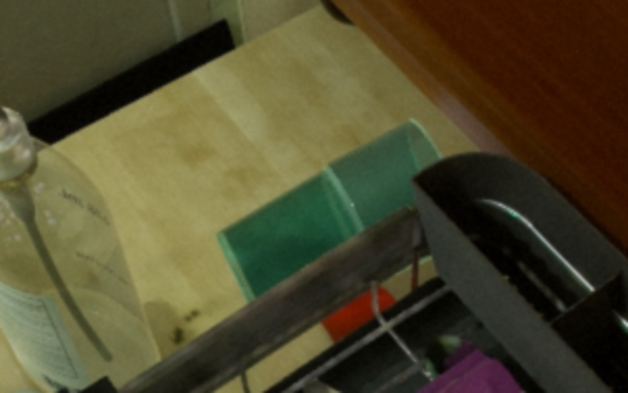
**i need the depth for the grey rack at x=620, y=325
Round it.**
Around 62 centimetres.

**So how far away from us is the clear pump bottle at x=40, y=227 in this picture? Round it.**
Around 59 centimetres.

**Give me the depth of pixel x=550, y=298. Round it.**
Around 67 centimetres.

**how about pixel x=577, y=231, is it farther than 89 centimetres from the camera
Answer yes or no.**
No.

